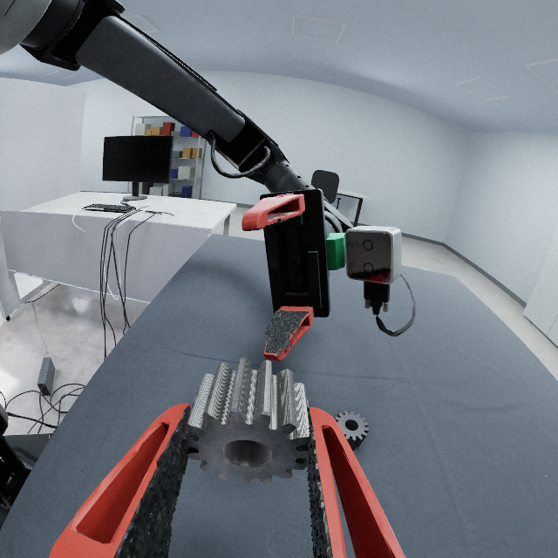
> Checking: how far is the surface at x=274, y=428 from the metal gear seen at x=231, y=432? Answer in a sentence.
A straight line from the surface at x=274, y=428 to the metal gear seen at x=231, y=432 would be 1.2 cm long.
> Checking: how far is the surface at x=167, y=202 from the surface at x=56, y=481? Answer in a sentence.
A straight line from the surface at x=167, y=202 to the surface at x=56, y=481 would be 188.1 cm long.
> Checking: how far is the surface at x=80, y=54 from the surface at x=473, y=513? Answer in a sentence.
A straight line from the surface at x=80, y=54 to the surface at x=473, y=513 would be 70.6 cm long.
> Checking: how far is the surface at x=221, y=496 from the surface at x=413, y=461? Answer in a sentence.
A straight line from the surface at x=221, y=496 to the surface at x=413, y=461 would be 21.4 cm long.
> Nearer to camera: the surface at x=473, y=513, or the surface at x=274, y=428? Answer in a sentence.
Out of the surface at x=473, y=513 and the surface at x=274, y=428, closest to the camera is the surface at x=274, y=428.
